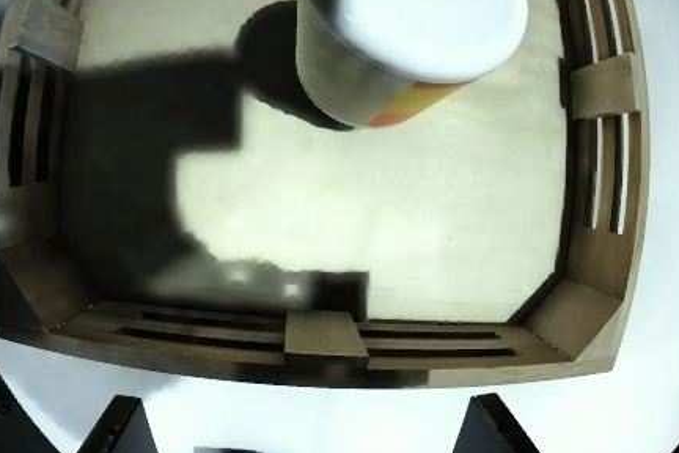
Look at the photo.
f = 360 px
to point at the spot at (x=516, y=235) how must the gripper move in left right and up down Right: 111 millimetres, up: 28 millimetres
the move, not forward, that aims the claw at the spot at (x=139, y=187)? Left: 77 millimetres, up: 49 millimetres
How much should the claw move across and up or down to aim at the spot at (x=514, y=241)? Right: 111 millimetres, up: 25 millimetres
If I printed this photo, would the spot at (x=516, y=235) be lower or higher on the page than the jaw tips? Higher
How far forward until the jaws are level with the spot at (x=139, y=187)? 87 millimetres
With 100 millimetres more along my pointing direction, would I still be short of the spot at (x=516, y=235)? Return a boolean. False
